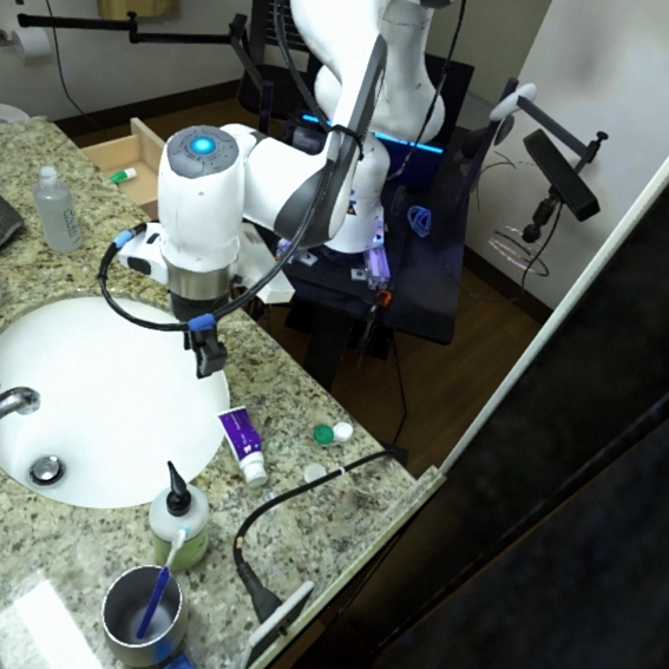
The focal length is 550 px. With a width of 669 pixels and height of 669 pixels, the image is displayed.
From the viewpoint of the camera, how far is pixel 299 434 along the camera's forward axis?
874 mm

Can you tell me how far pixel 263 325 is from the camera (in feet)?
6.831

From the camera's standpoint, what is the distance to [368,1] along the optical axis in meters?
0.605

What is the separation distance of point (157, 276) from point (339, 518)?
426 millimetres

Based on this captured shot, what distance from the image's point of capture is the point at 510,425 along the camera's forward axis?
0.706 m

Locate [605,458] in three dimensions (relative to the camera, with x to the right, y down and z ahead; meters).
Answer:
(0.291, 0.132, 0.587)

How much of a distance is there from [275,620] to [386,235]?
1.072 m

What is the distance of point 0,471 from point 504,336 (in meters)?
1.923

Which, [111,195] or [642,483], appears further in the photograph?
[111,195]

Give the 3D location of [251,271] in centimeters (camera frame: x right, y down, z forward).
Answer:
(-10.1, -7.7, 67.6)

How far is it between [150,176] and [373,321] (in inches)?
28.08

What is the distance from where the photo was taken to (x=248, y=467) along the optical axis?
0.794 meters

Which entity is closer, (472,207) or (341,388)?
(341,388)

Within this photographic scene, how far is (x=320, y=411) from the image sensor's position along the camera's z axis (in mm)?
909

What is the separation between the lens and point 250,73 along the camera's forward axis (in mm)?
1398

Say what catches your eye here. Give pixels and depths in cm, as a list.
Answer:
- purple tube (250, 441): 81.8 cm
- faucet (0, 405): 73.0 cm
- toilet paper (34, 39): 210.5 cm

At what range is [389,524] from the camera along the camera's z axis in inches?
28.71

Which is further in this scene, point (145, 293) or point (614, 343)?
point (145, 293)
